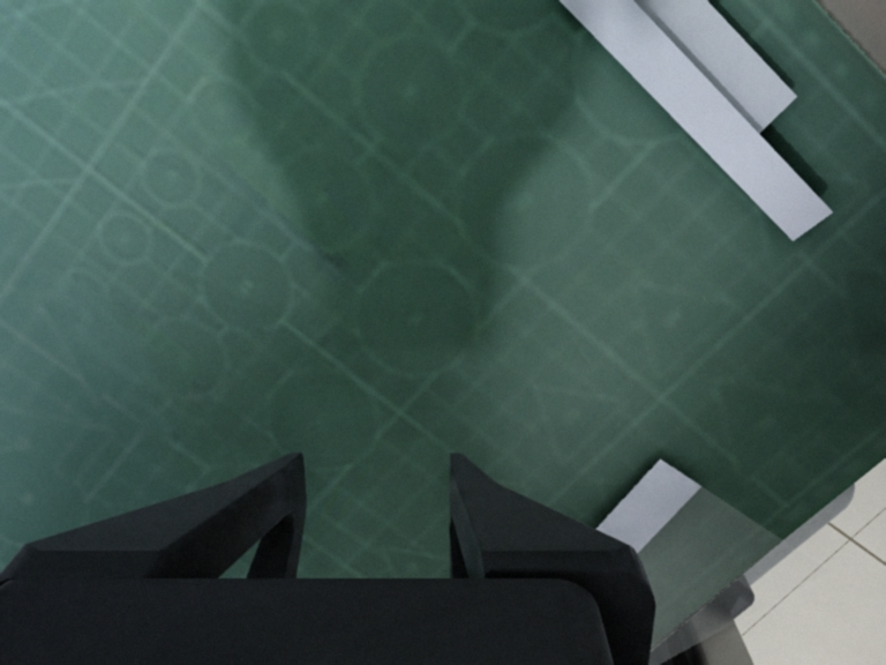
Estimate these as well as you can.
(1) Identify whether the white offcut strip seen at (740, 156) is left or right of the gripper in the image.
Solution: right
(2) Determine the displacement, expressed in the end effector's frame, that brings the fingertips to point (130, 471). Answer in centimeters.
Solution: left 7.5; down 2.6; forward 4.5
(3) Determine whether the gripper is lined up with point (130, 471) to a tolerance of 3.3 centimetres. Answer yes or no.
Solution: no
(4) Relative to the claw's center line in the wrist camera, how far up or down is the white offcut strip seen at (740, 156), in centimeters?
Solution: up 6.4
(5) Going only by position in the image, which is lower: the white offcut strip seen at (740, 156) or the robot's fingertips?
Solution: the robot's fingertips
